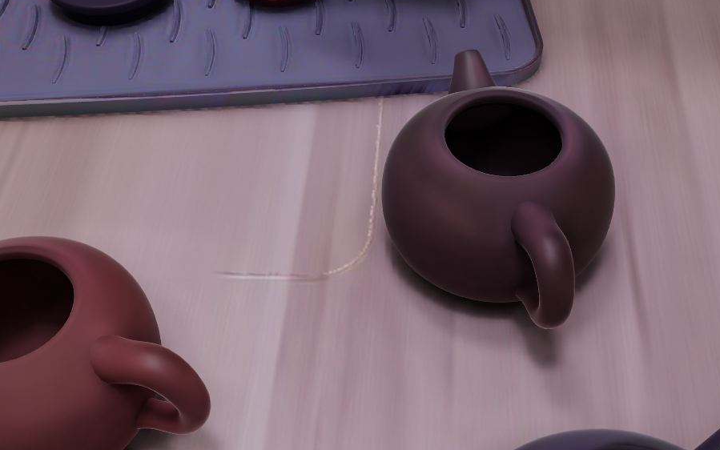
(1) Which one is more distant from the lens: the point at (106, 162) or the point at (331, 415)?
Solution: the point at (106, 162)
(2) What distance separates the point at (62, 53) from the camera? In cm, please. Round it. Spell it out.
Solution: forty-five centimetres
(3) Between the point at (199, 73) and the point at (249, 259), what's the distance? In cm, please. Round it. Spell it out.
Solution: ten centimetres
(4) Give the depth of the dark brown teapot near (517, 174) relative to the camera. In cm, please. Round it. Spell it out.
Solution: thirty-nine centimetres
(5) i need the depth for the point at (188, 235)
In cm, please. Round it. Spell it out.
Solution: thirty-eight centimetres
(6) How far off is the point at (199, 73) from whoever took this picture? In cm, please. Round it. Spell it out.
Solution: forty-four centimetres
